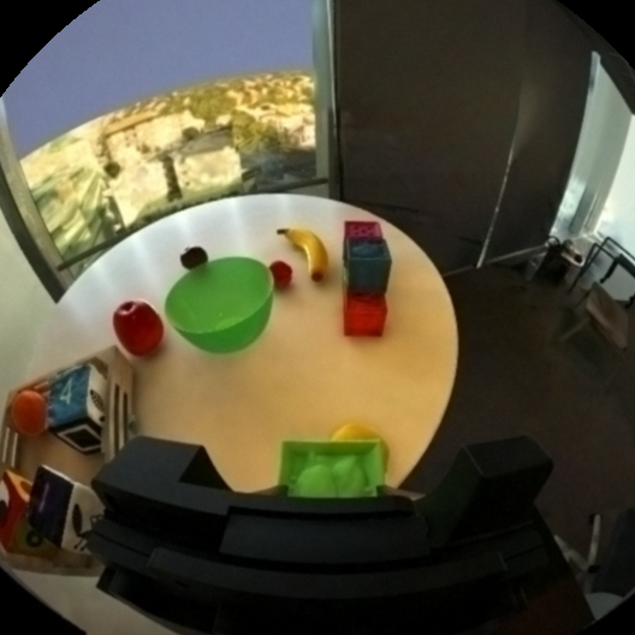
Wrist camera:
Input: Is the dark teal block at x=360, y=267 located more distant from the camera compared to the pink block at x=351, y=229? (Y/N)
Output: N
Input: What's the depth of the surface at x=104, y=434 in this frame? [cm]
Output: 23.4
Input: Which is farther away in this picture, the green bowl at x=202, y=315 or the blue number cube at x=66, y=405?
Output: green bowl
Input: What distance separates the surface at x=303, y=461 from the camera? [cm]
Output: 13.1
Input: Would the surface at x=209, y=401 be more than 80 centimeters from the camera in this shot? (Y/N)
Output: N
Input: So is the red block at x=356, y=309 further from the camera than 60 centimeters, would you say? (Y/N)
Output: N
